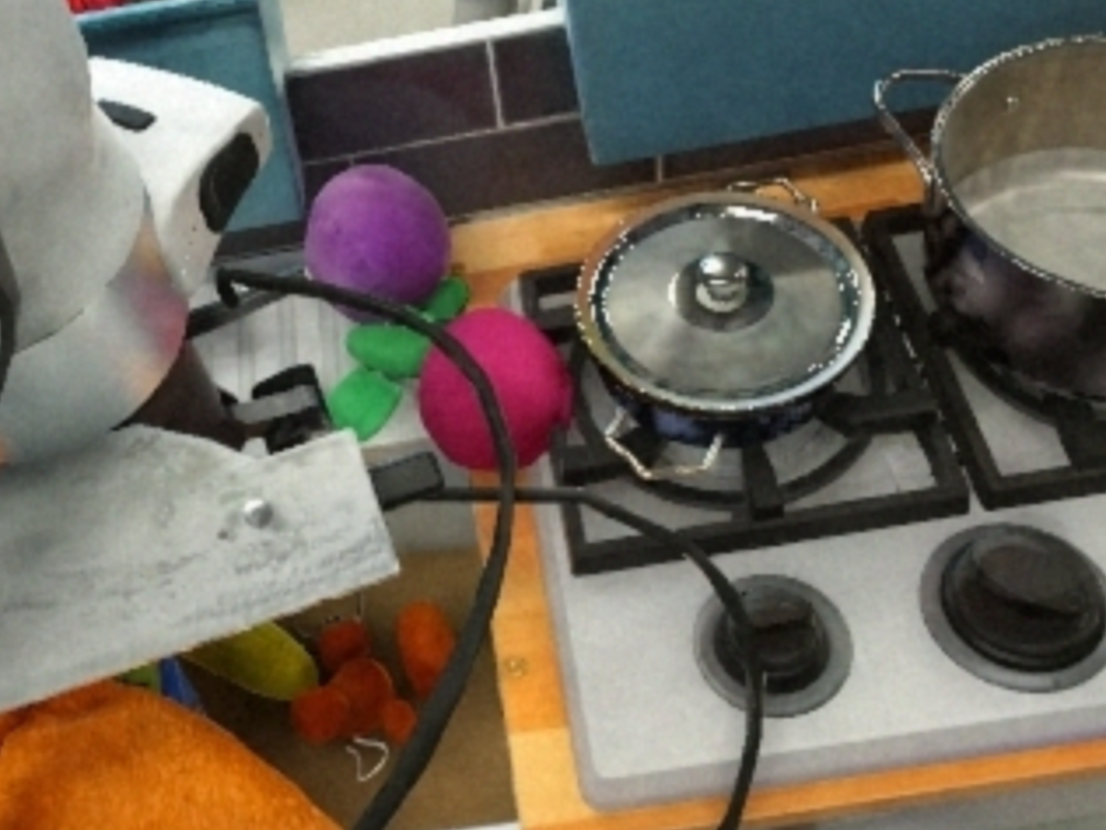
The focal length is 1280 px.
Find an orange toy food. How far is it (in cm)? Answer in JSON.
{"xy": [351, 709], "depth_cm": 50.8}
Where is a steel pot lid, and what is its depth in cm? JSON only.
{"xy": [719, 271], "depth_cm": 43.1}
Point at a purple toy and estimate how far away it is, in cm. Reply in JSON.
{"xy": [411, 232], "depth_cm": 51.3}
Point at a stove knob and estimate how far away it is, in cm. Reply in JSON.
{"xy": [1016, 572], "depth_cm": 39.9}
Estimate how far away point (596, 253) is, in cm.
46.4
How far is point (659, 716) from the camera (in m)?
0.409
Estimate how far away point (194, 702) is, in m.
0.505
